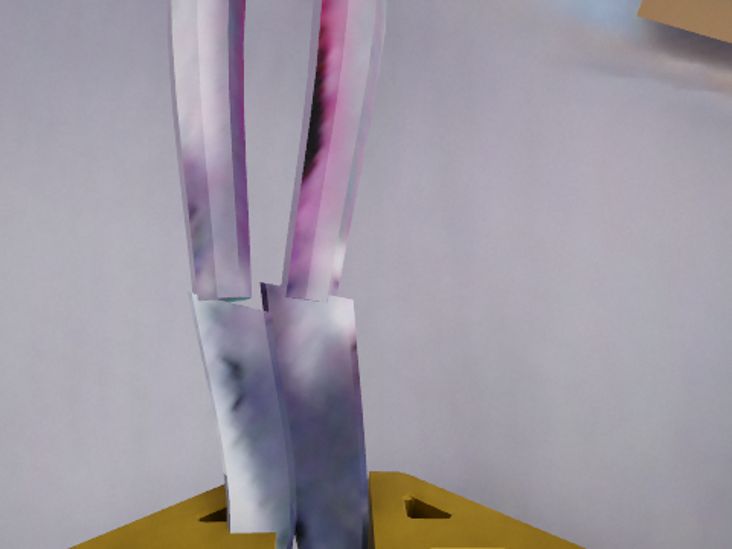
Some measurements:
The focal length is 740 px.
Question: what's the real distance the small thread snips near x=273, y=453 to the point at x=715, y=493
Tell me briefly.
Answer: Estimated: 83 mm.

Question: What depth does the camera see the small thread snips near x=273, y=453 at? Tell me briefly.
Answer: Its depth is about 75 mm.

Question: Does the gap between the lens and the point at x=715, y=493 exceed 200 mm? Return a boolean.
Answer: False

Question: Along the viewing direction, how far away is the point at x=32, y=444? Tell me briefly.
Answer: The depth is 144 mm.

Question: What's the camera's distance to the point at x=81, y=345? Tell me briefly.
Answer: About 149 mm.

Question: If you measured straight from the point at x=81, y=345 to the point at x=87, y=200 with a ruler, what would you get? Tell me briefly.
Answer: About 30 mm, straight-line.

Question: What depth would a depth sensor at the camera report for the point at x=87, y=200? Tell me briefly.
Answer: The point at x=87, y=200 sits about 155 mm away.

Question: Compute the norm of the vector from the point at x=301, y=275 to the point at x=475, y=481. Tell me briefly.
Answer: I get 67 mm.

